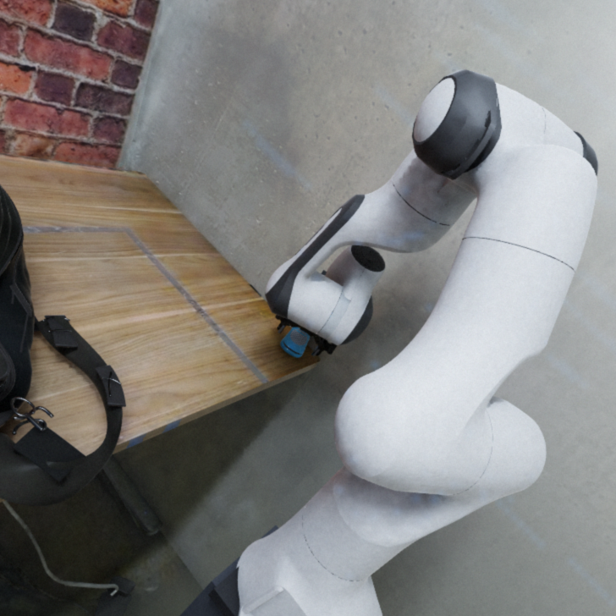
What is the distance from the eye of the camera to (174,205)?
134.4 centimetres

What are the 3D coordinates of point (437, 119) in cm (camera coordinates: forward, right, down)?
(49.7, 13.1, -18.8)

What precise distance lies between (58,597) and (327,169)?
127.5 centimetres

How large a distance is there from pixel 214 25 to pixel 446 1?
1.858ft

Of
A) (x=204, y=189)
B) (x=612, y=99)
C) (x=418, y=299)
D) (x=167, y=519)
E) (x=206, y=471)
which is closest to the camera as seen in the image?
(x=612, y=99)

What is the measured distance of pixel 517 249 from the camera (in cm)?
42.8

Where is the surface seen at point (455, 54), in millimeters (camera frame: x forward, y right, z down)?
(924, 275, -468)

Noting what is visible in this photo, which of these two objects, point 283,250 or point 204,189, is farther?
point 204,189

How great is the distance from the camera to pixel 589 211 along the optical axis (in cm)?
43.9

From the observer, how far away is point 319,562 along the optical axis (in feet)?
1.72

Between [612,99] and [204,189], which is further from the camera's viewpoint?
[204,189]

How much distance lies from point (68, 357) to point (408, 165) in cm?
55.6

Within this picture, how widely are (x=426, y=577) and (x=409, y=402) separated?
86.6 cm

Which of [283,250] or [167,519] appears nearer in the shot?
[283,250]

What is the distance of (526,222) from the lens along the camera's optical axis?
42.8cm

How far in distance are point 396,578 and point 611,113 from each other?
1040 mm

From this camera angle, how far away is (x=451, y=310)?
45.1 centimetres

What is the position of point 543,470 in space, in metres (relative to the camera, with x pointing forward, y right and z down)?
(0.908, 0.455, 0.315)

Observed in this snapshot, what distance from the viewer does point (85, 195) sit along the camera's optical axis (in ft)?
3.74

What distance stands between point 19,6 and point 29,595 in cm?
133.5

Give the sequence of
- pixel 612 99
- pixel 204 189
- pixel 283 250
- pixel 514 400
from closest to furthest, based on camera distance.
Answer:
pixel 612 99 → pixel 514 400 → pixel 283 250 → pixel 204 189

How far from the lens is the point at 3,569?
4.068ft

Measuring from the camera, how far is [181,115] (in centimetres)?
129.6
